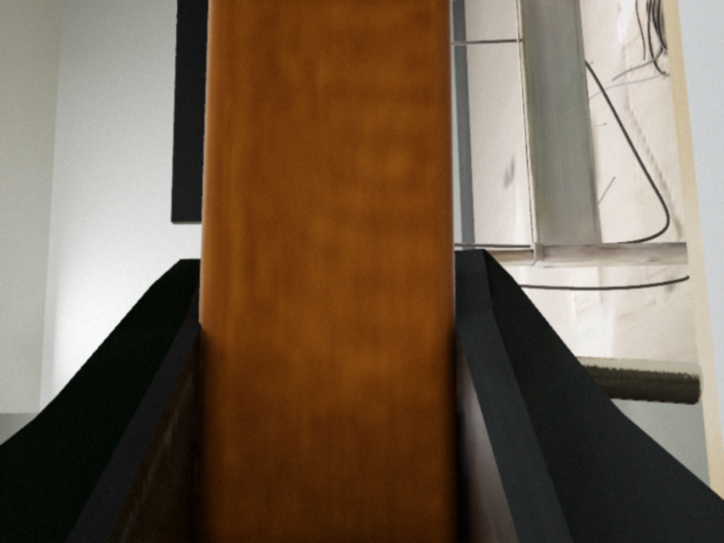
ok so the spot at <258, 14> and the spot at <187, 148>, which one is further away from the camera in this shot
It would be the spot at <187, 148>.

The spot at <589, 231> vs the spot at <707, 0>, which is nearer the lens?
The spot at <707, 0> is in front.

Compare the depth of the spot at <287, 319> and the spot at <714, 245>. Which is farther?
The spot at <714, 245> is further away.

What's the camera's distance to the spot at <457, 388>, in centimetres?
It's roughly 6.8 cm from the lens.

